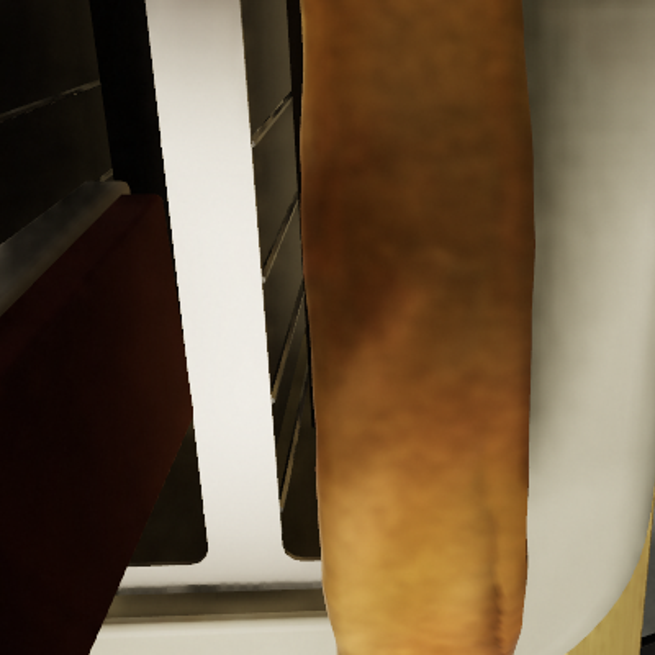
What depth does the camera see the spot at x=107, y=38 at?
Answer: About 6.8 inches
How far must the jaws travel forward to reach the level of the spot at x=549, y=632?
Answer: About 1.2 inches
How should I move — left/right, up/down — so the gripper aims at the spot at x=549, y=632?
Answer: 0.7 inches to the right, then 2.8 inches down
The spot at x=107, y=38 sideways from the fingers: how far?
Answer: 2.5 inches to the left
